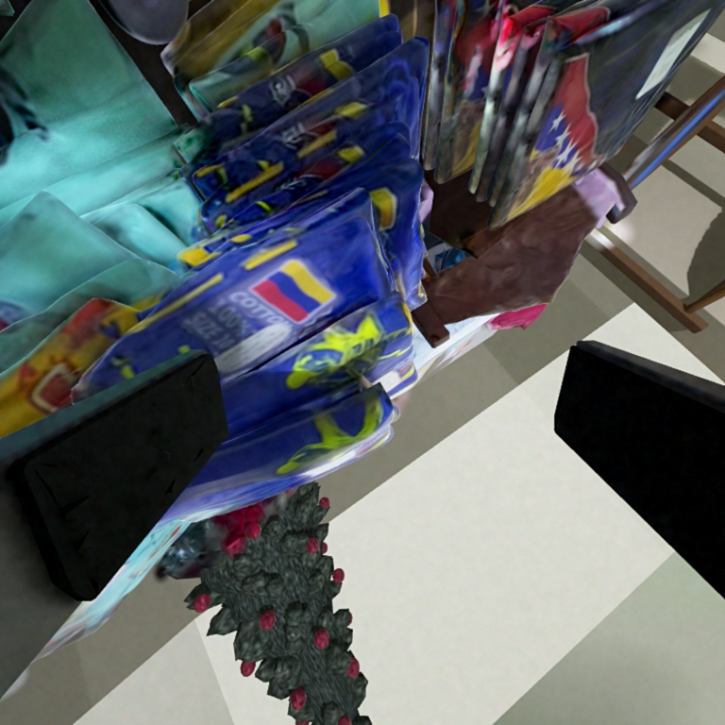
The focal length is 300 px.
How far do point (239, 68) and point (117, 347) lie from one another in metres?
0.224

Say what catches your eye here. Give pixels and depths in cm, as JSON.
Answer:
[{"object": "dark shirt pack", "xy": [519, 81], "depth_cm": 27.6}, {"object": "blue pack", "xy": [348, 433], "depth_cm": 16.6}]

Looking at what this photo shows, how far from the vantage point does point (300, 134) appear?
0.681 feet

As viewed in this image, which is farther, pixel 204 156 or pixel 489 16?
pixel 489 16

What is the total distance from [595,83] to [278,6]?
0.268 meters

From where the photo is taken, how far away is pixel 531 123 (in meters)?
0.275

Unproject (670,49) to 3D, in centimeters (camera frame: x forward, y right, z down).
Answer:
(28.0, 28.8, -29.2)

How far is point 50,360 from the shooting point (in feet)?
0.519

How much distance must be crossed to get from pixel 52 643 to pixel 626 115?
2.388ft

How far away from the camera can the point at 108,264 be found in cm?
18.1

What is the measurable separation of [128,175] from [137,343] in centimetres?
16.8

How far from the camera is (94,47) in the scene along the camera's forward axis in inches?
7.21

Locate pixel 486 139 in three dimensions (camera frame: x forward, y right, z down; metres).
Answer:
(0.342, 0.142, -0.255)

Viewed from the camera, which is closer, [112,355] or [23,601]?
[23,601]

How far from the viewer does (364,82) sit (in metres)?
0.201

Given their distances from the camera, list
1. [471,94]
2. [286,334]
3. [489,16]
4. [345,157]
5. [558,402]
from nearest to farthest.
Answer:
[558,402] < [286,334] < [345,157] < [489,16] < [471,94]

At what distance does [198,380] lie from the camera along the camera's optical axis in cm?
6.9

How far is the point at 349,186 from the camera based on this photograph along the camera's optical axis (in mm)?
199
